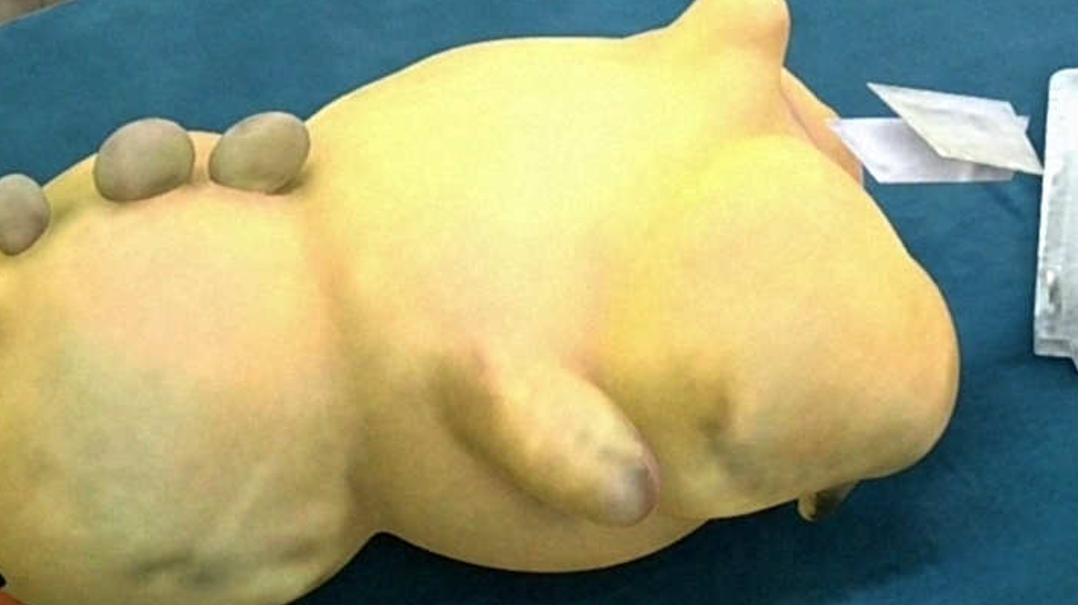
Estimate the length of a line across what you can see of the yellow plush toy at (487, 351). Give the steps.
Physical size ≈ 10.8 cm
Endpoints: (416, 63), (542, 571)
Size in pixels = √((542 − 416)² + (571 − 63)²) = 523 px
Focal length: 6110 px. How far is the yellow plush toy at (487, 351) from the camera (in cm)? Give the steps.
Depth = focal length × physical size ÷ size in pixels = 6110 × 10.8 ÷ 523 = 126.2 cm
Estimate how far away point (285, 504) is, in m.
1.236
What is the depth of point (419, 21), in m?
1.438
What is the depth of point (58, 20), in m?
1.446
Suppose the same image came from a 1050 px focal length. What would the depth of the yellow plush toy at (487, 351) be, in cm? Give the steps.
Depth = focal length × physical size ÷ size in pixels = 1050 × 10.8 ÷ 523 = 21.7 cm
